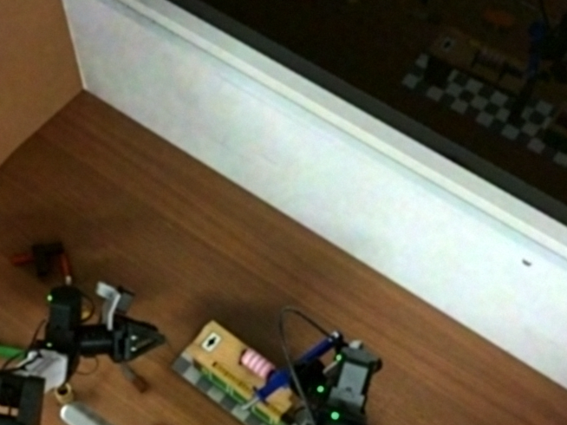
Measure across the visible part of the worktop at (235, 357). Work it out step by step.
Actual span ≈ 8.0 cm
Endpoints: (220, 378), (245, 345)
Span in pixels = √((245 − 220)² + (378 − 345)²) = 41 px
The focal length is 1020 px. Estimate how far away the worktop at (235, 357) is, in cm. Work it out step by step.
Distance from the camera = focal length × actual span ÷ span in pixels = 1020 × 8.0 ÷ 41 = 199.0 cm
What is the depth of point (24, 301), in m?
2.086
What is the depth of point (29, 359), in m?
1.661
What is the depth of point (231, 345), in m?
1.901
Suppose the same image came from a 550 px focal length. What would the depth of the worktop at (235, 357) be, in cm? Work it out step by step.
Distance from the camera = focal length × actual span ÷ span in pixels = 550 × 8.0 ÷ 41 = 107.3 cm
